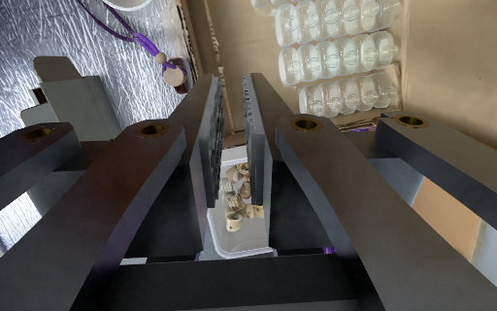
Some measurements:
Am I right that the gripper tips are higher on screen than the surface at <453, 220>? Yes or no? Yes.
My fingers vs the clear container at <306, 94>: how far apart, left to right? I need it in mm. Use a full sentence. In the left-right direction, the clear container at <306, 94> is displaced from the claw by 78 millimeters right.
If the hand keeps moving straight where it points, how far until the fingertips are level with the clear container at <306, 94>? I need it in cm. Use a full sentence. In the pointing direction, the distance still to close between the jaws and the clear container at <306, 94> is 15.9 centimeters.
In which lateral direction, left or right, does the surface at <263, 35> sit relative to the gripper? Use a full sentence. Relative to the end effector, the surface at <263, 35> falls on the right.
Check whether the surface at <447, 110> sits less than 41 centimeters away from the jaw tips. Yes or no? Yes
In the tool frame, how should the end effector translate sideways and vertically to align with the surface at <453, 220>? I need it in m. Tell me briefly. The gripper should go 0.173 meters right and 0.112 meters down.
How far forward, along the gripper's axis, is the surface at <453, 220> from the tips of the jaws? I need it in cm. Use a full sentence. Along the tool axis, the surface at <453, 220> sits beyond the tool tip by 3.3 centimeters.
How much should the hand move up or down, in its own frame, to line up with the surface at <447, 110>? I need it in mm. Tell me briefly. Go 33 millimeters down.
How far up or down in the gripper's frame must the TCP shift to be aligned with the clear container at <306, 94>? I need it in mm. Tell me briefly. Go 48 millimeters down.
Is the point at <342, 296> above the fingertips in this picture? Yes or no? No.
